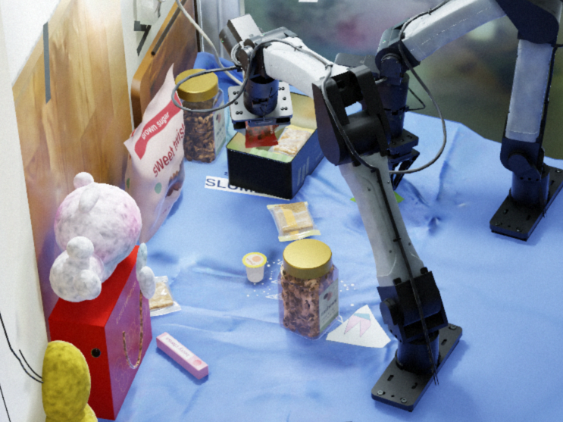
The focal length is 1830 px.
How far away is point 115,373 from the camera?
106.95 inches

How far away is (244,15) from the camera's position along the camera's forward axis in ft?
9.739

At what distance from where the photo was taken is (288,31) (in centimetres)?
289.0

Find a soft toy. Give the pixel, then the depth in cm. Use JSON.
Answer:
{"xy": [62, 389], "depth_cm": 254.7}

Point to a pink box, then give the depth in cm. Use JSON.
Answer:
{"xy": [170, 347], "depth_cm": 284.6}

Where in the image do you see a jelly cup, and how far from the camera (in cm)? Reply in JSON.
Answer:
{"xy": [252, 269], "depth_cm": 297.7}

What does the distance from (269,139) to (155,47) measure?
26.6cm

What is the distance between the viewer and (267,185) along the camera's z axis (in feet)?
10.417

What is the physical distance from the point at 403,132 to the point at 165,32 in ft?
1.533

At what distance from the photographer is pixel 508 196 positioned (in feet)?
10.261

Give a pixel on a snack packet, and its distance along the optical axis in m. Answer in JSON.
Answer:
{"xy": [301, 223], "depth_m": 3.079}

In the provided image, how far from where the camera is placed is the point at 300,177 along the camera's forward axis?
3.189 m

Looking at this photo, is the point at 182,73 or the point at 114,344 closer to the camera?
the point at 114,344

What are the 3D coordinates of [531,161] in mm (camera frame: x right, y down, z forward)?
(414, -82, 3036)

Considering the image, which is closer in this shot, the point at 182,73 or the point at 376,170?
the point at 376,170

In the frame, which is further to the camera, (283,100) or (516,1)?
(283,100)

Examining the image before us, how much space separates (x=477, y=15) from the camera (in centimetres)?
290.3

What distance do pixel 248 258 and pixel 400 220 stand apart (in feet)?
1.157

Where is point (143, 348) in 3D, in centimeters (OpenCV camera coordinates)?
(-21.5, 21.3, 284.9)

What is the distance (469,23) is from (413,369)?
56.6 centimetres

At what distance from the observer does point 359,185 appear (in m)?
2.717
